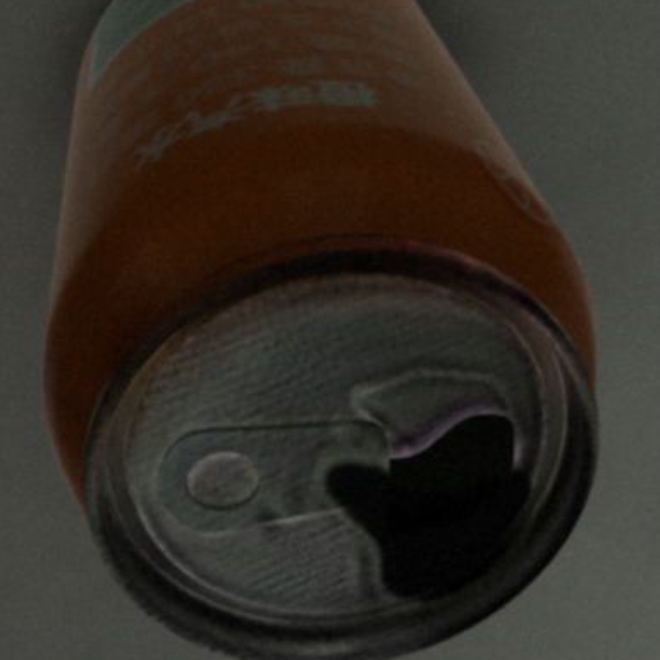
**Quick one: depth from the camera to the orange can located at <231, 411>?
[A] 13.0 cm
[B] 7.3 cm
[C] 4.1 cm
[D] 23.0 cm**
A

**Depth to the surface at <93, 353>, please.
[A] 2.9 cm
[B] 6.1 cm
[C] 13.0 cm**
C

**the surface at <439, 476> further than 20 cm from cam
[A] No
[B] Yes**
A

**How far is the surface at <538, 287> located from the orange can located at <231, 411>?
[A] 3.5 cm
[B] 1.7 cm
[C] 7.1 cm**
A

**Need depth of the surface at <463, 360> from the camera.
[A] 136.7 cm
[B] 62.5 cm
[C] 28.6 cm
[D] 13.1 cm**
D

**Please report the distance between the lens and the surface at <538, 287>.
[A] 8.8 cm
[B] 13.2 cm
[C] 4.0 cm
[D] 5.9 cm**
B

